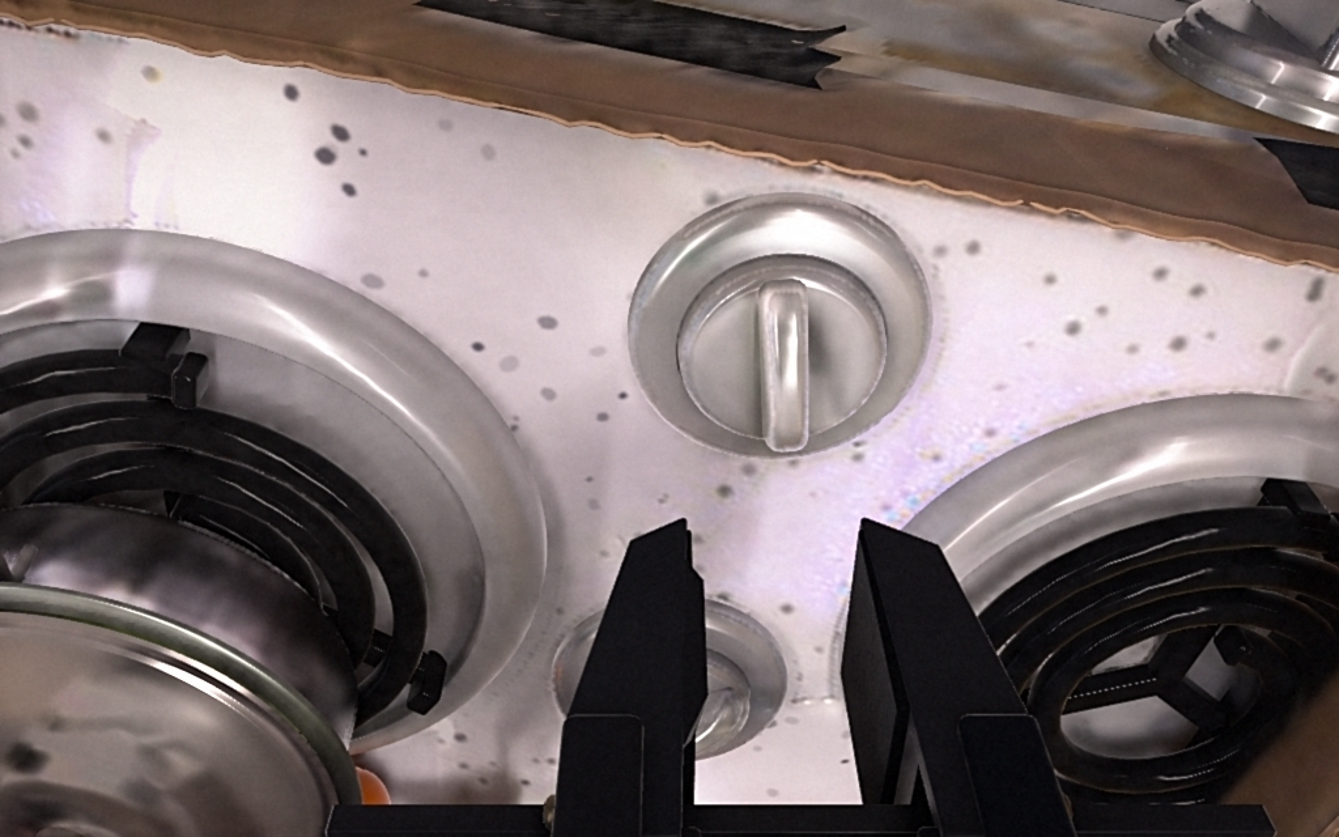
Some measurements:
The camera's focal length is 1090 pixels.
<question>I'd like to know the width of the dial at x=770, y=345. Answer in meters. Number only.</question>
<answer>0.034</answer>
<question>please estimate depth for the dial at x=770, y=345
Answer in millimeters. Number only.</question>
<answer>168</answer>
